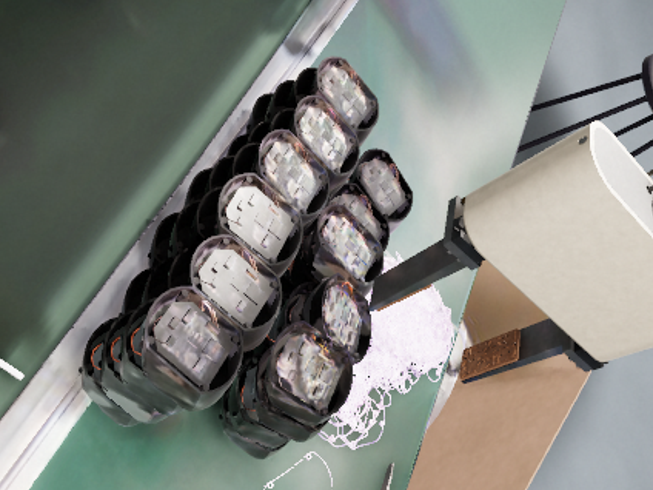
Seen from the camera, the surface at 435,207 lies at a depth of 108.3 centimeters.
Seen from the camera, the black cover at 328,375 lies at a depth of 66.6 centimeters.
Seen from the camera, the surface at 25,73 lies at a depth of 71.8 centimeters.
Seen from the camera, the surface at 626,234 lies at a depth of 41.2 centimeters.
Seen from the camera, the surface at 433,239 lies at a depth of 105.8 centimeters.
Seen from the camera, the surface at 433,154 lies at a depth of 111.9 centimeters.
